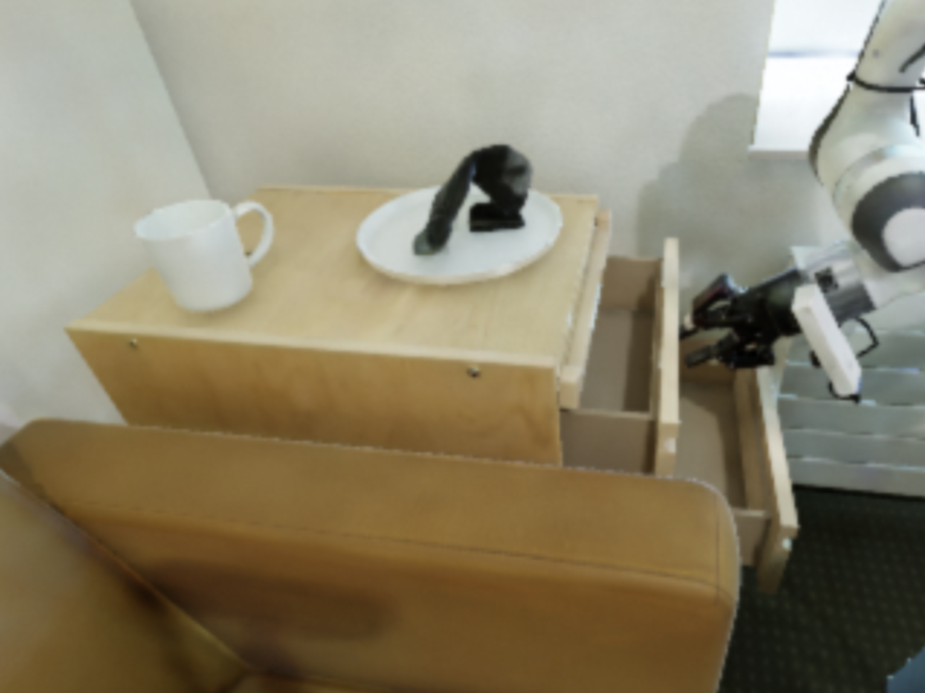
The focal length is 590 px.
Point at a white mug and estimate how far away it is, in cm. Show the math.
Position in the image: (198, 236)
Edges: (190, 200), (240, 301)
Size in pixels = sqrt((240 - 190)^2 + (301 - 200)^2) = 113 px
Actual size ≈ 12.4 cm
Depth = focal length * actual size / size in pixels = 590 * 12.4 / 113 = 64.7 cm
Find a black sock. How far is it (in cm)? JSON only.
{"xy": [514, 178], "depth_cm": 74.3}
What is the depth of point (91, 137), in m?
0.86
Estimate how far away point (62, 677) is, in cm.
47.5
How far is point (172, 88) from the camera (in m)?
0.98
